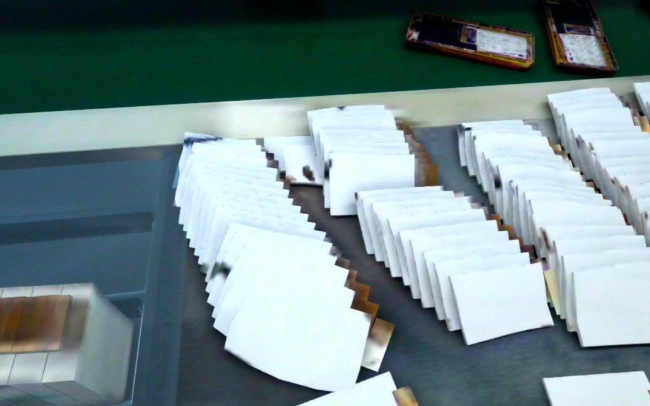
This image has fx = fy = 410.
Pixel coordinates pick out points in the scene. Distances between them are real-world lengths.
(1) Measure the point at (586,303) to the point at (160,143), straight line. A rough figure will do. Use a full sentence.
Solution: The segment joining the point at (586,303) and the point at (160,143) has a length of 0.30 m.
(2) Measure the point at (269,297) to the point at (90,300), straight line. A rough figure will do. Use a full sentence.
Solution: The segment joining the point at (269,297) and the point at (90,300) has a length of 0.09 m.
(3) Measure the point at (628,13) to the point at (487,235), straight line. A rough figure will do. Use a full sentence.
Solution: The segment joining the point at (628,13) and the point at (487,235) has a length of 0.38 m.
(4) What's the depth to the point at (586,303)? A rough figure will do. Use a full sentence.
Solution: Relative to the camera, the point at (586,303) sits at a depth of 0.24 m.
